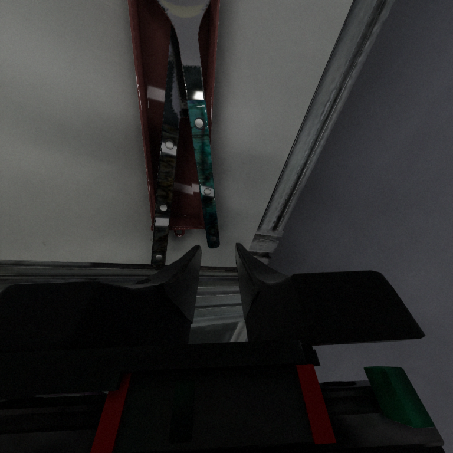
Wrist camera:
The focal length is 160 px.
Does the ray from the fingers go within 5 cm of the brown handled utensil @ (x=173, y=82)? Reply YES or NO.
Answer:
NO
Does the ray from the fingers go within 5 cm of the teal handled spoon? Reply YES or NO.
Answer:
NO
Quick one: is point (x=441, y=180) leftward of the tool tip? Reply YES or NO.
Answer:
NO
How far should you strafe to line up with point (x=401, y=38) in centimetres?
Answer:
right: 19 cm
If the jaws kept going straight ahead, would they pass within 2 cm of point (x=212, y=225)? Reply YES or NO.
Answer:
YES
